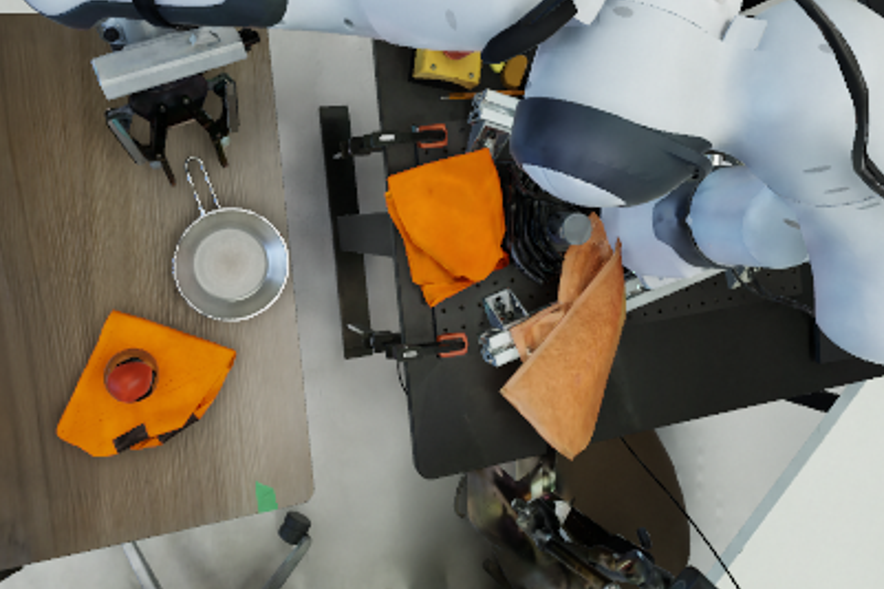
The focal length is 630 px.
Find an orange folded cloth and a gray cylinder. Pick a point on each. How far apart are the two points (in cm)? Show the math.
Orange folded cloth: pixel (199, 369), depth ≈ 77.0 cm
Gray cylinder: pixel (563, 232), depth ≈ 78.1 cm
Gap across the image ≈ 47.5 cm
Depth gap = 78.1 - 77.0 = 1.1 cm
Straight-line distance = sqrt(gap across the image^2 + depth gap^2) = sqrt(47.5^2 + 1.1^2) = 47.5 cm
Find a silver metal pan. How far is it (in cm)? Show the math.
Pixel: (234, 263)
Edge pixels: (177, 288), (248, 209)
Span in the image = sqrt((248 - 177)^2 + (288 - 209)^2) = 106 px
Physical span ≈ 12.5 cm
Distance = focal length * physical span / span in the image = 630 * 12.5 / 106 = 74.3 cm
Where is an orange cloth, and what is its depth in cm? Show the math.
Pixel: (455, 221)
Edge pixels: (433, 163), (473, 284)
Span in the image = sqrt((473 - 433)^2 + (284 - 163)^2) = 127 px
Physical span ≈ 16.0 cm
Distance = focal length * physical span / span in the image = 630 * 16.0 / 127 = 79.4 cm
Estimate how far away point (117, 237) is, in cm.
75.2
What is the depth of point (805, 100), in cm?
33.6
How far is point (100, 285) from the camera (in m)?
0.747
